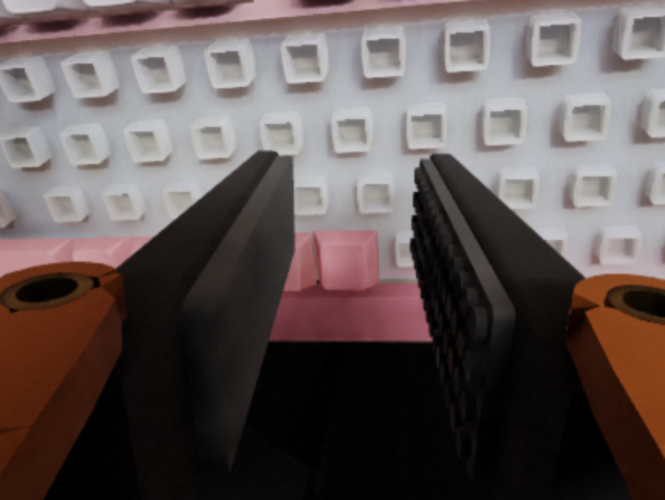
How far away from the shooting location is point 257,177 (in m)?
0.088

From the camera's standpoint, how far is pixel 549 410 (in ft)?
0.128

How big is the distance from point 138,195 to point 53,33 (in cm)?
4.8

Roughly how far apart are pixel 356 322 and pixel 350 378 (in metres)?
0.301

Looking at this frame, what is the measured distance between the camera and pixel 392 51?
0.130 m

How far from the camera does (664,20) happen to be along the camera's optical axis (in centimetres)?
11.6

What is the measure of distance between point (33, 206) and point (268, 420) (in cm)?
56.4

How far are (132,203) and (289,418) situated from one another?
1.859ft

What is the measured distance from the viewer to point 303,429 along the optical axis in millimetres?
686

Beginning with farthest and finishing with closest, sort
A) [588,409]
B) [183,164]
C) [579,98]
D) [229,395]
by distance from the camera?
[183,164] → [579,98] → [229,395] → [588,409]

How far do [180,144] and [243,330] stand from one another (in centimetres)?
10.4

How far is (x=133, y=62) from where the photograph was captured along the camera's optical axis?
133 millimetres

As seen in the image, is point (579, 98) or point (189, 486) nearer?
point (189, 486)

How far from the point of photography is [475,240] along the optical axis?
0.064 metres

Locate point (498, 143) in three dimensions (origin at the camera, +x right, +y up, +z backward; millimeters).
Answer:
(41, 26, -133)

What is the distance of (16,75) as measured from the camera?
14.6 cm

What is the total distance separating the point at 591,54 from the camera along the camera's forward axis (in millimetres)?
125

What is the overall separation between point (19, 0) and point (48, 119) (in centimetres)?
4.0

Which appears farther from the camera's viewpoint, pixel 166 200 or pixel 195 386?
pixel 166 200

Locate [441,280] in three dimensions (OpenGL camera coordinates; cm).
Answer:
(1.4, -0.4, -7.1)

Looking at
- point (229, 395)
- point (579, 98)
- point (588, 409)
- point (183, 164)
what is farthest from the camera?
point (183, 164)

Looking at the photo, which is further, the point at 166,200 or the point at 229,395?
the point at 166,200

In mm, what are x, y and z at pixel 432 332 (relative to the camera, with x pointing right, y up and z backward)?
(14, -12, -78)
